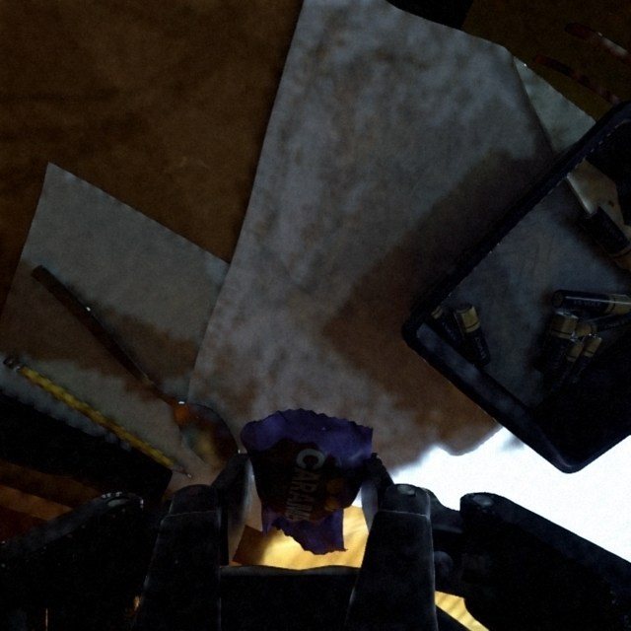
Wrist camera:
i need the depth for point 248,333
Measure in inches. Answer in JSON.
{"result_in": 10.5}
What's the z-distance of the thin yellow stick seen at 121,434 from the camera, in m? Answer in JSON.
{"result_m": 0.289}
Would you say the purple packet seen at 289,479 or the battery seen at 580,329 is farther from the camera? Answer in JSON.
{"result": "battery"}
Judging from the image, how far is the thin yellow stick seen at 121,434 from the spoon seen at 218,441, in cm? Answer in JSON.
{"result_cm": 8.3}
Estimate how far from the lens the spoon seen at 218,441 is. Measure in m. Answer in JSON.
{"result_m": 0.287}
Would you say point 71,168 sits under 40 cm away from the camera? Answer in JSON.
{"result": true}
